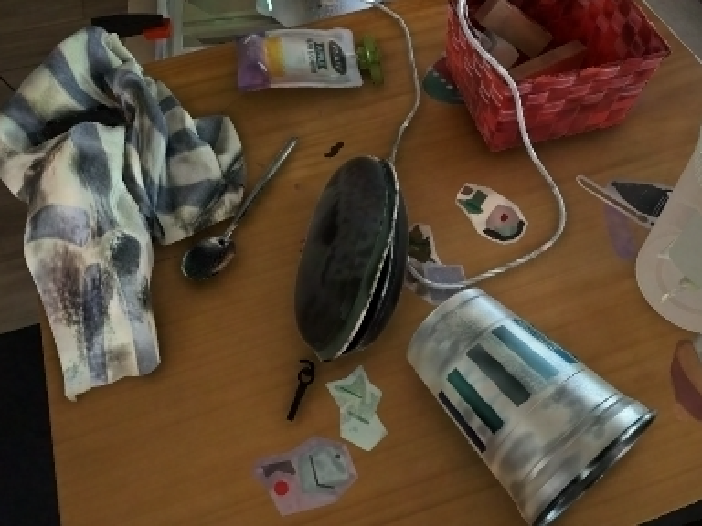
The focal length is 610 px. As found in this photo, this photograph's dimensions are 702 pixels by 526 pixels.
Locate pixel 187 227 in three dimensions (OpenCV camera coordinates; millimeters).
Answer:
(-126, -27, 468)

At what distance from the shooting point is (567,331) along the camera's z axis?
0.437m

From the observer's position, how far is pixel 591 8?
53.2 cm

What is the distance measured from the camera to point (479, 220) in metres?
0.485

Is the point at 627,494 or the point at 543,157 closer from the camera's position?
the point at 627,494

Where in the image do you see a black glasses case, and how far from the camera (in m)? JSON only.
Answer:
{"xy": [364, 280], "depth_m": 0.383}

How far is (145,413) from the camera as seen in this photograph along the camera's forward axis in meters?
0.409

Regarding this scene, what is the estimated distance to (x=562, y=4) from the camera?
1.798ft

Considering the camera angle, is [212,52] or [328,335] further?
[212,52]

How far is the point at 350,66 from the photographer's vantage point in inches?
21.92

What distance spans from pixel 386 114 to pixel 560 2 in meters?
0.182

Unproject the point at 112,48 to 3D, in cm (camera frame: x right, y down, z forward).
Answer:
(-21.0, -18.9, 53.6)

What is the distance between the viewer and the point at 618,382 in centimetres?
41.7

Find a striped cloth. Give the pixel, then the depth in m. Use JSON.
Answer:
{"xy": [105, 229], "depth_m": 0.422}

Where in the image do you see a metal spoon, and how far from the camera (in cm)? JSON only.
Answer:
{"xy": [202, 262], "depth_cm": 46.3}

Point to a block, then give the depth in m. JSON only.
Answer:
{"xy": [507, 28], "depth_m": 0.534}

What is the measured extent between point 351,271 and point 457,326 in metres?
0.072

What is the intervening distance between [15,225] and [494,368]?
160.9 centimetres

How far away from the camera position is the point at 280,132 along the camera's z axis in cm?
53.4

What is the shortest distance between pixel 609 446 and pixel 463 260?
0.634 ft

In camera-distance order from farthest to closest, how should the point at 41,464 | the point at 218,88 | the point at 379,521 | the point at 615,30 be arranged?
the point at 41,464
the point at 218,88
the point at 615,30
the point at 379,521
